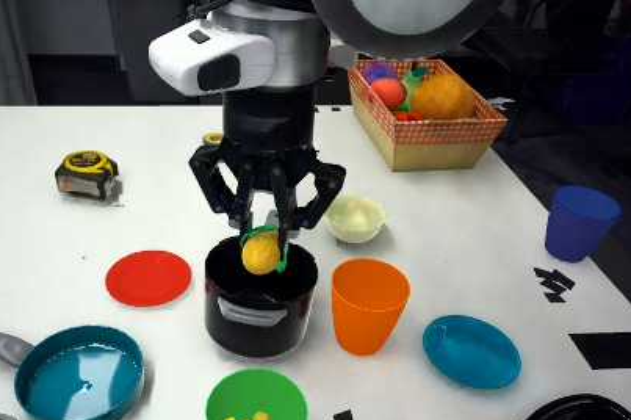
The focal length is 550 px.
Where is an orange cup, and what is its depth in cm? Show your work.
Pixel: (360, 326)
Edge pixels: (371, 258), (371, 355)
Size in pixels = 355 - 258 = 97 px
Physical size ~ 9.9 cm
Depth = focal length * physical size / size in pixels = 550 * 9.9 / 97 = 56.1 cm
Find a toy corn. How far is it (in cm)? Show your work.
Pixel: (263, 253)
Edge pixels: (259, 225), (267, 272)
Size in pixels = sqrt((267 - 259)**2 + (272 - 225)**2) = 48 px
Physical size ~ 4.4 cm
Depth = focal length * physical size / size in pixels = 550 * 4.4 / 48 = 50.4 cm
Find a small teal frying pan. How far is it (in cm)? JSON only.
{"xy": [82, 384], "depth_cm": 52.4}
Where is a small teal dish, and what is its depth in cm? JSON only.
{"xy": [492, 359], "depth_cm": 57.4}
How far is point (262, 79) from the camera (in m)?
0.383
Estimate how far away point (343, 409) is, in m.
0.520
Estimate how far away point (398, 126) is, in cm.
81.1
